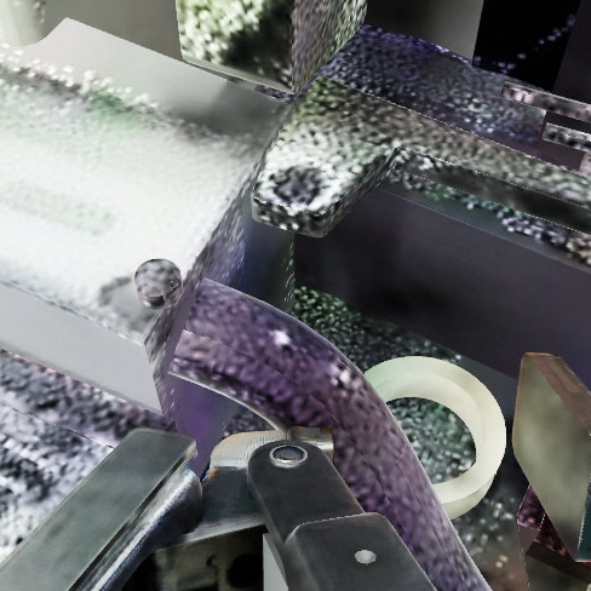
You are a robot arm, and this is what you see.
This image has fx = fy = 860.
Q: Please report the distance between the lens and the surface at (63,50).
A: 16.4 cm
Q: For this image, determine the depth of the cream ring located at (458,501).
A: 16.3 cm
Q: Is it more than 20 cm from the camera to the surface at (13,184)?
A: No
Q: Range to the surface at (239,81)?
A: 23.0 cm
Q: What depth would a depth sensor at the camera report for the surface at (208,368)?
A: 13.2 cm
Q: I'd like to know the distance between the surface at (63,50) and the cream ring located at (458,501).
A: 11.4 cm
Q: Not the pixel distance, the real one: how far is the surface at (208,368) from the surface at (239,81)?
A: 11.9 cm
